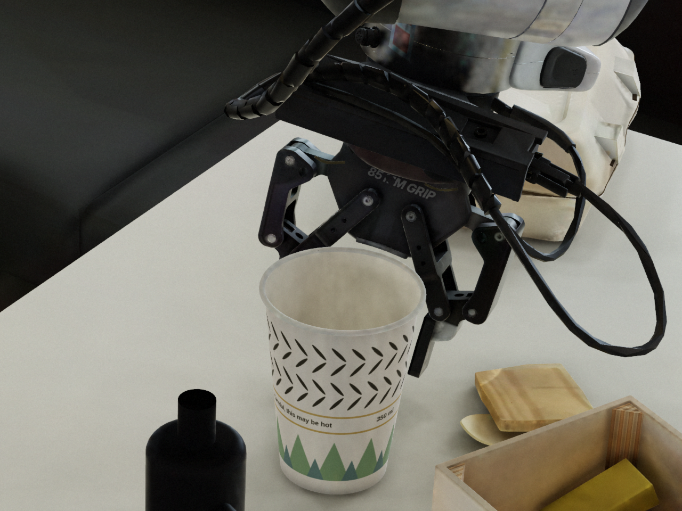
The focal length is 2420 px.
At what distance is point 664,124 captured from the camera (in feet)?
7.529

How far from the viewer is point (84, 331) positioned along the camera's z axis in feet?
4.753

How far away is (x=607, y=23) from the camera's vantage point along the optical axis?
3.867 ft

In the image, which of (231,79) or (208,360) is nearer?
(208,360)

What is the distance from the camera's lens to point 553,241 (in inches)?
61.76

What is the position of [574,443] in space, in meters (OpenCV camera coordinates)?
(0.124, 0.100, 1.289)

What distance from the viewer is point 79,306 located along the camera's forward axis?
1473 mm

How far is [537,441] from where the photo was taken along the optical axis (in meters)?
1.270

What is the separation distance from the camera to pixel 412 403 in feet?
4.586

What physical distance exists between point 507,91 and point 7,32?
934 mm

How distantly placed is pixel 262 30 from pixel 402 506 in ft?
3.892

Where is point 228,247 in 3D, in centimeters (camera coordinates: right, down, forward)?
(-7.2, -0.5, 154.3)

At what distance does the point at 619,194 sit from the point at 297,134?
228 mm

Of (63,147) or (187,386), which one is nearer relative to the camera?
(187,386)

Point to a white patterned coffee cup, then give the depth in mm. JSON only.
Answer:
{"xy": [361, 344], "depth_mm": 1256}

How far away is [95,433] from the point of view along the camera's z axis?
1.357 meters

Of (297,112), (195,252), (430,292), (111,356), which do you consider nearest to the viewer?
(297,112)

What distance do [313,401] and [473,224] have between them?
136 mm
